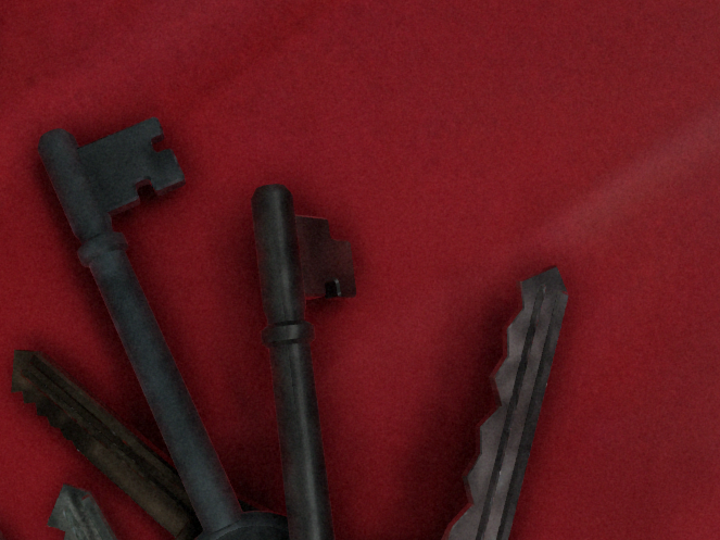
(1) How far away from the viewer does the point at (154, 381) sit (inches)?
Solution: Approximately 4.4 inches.
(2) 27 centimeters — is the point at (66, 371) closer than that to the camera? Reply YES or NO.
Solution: YES
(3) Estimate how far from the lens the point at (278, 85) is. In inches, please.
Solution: Somewhere near 4.9 inches.
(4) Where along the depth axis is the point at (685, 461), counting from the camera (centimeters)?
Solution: 11.9 centimeters, roughly.
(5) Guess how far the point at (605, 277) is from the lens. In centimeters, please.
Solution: Close to 12.2 centimeters.
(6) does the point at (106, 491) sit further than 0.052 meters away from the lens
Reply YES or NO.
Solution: YES
